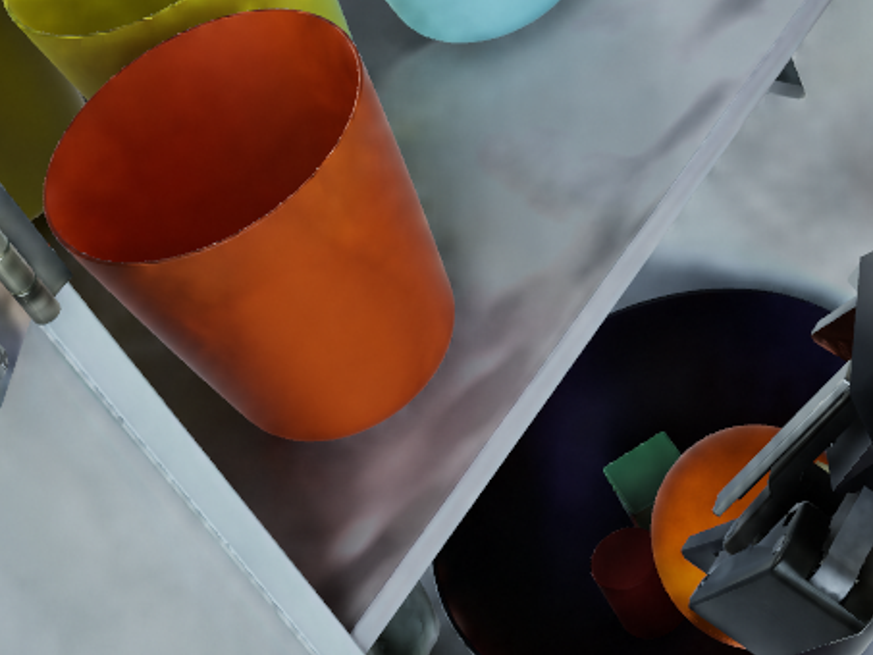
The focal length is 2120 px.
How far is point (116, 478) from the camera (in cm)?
40.0
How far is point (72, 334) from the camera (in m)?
0.387
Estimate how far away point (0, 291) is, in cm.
37.1
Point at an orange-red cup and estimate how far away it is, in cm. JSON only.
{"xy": [247, 230], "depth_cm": 44.2}
